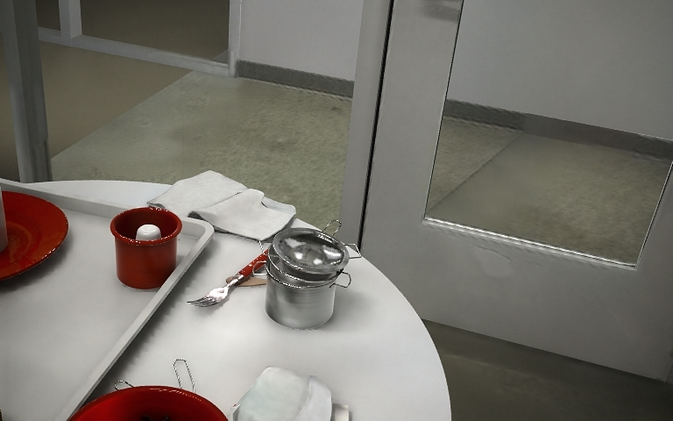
(1) Tell me by how much the white folded cloth @ (x=201, y=197) is farther from the camera than the red handled fork @ (x=218, y=294). [inches]
Solution: Around 7.4 inches
(2) From where this photo was taken, how far away is the point at (x=107, y=381), in inches?
Solution: Around 32.4 inches
(3) How far away from the viewer does the metal steamer pot @ (x=301, y=273) sit, in inches?
Solution: Around 35.5 inches
(4) How far is the red handled fork @ (x=218, y=294) to the white folded cloth @ (x=201, y=197), in inches?
Solution: Around 9.3 inches
(5) How far away does the point at (x=464, y=338) sit from the point where this was shot, in inches?
Solution: Around 84.8 inches
(6) The point at (x=231, y=182) is how far from the camera, in inches?
Solution: Around 47.7 inches
